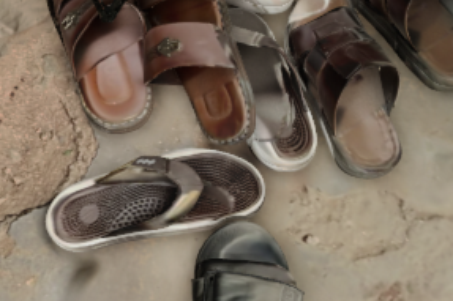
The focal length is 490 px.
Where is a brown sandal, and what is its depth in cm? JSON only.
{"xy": [194, 27], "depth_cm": 58.0}
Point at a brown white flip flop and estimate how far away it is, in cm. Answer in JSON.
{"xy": [119, 218], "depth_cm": 59.3}
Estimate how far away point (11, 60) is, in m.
0.667
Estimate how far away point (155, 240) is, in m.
0.615
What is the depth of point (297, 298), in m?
0.559
